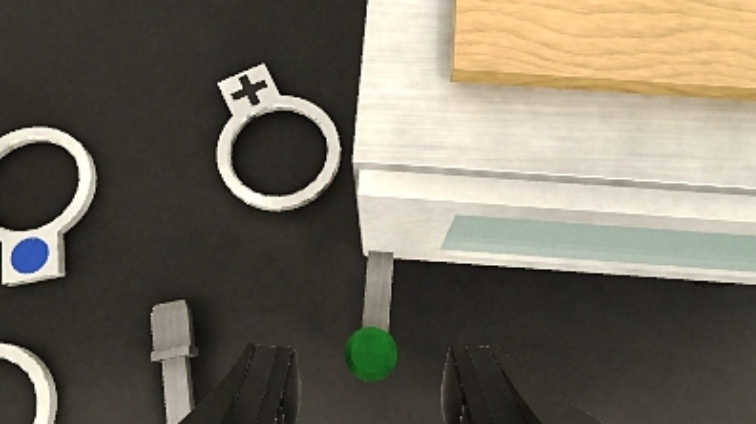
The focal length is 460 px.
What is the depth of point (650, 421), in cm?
20.3
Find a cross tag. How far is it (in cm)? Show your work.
Position in the image: (245, 86)
Opposite edges: (219, 137), (337, 137)
Apparent size = 337 − 219 = 118 px
True size ≈ 5.9 cm
Depth = focal length × true size ÷ apparent size = 460 × 5.9 ÷ 118 = 23.0 cm
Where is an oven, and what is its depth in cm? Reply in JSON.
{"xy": [455, 157], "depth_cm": 12.8}
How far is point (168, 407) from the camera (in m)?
0.19
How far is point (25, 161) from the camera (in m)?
0.23
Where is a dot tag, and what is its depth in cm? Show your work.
Position in the image: (42, 253)
Opposite edges: (2, 262), (52, 128)
Apparent size = √((52 − 2)² + (262 − 128)²) = 143 px
True size ≈ 7.1 cm
Depth = focal length × true size ÷ apparent size = 460 × 7.1 ÷ 143 = 22.8 cm
